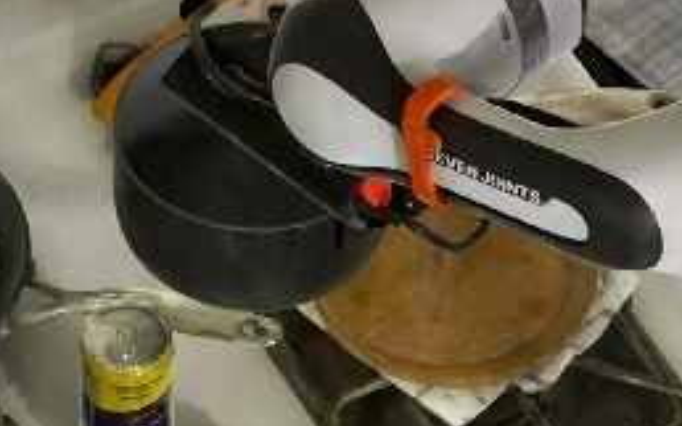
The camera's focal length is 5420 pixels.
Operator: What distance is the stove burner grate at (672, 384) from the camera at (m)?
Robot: 3.3 metres
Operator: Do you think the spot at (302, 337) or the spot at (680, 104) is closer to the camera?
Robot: the spot at (680, 104)
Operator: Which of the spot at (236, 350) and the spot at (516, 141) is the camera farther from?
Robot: the spot at (236, 350)
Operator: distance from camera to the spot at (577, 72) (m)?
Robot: 3.5 metres
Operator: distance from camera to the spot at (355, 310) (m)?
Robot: 3.4 metres
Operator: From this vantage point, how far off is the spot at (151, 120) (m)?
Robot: 3.2 metres
